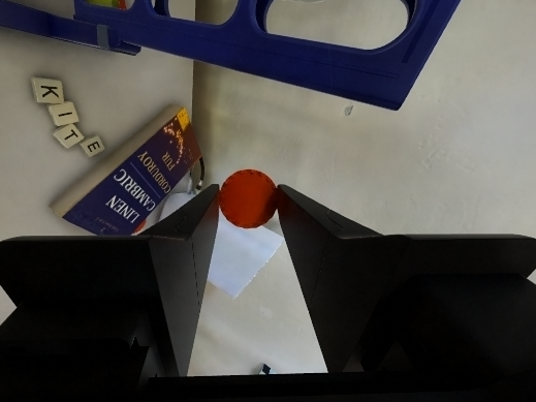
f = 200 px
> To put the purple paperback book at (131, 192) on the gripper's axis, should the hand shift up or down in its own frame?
down
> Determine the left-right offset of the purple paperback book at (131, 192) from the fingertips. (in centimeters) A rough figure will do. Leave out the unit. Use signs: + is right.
-14
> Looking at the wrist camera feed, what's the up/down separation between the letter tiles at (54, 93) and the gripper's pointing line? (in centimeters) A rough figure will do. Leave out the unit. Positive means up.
4
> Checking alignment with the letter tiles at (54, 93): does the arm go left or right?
left
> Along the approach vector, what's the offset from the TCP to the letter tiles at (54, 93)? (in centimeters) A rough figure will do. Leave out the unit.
10
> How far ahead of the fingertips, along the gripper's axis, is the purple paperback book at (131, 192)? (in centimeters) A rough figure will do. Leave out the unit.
14
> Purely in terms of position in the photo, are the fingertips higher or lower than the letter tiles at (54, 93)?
lower
